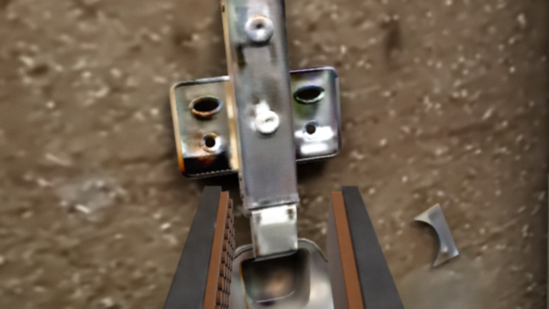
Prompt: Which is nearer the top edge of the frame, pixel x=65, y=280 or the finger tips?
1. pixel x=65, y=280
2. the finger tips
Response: 2. the finger tips

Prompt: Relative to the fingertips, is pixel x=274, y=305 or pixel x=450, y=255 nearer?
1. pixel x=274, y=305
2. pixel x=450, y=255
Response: 1. pixel x=274, y=305

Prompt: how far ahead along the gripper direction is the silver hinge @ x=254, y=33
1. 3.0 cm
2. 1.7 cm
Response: 1. 3.0 cm

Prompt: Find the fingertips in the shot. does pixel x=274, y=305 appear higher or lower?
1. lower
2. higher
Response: 1. lower

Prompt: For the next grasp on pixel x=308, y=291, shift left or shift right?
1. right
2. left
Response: 1. right

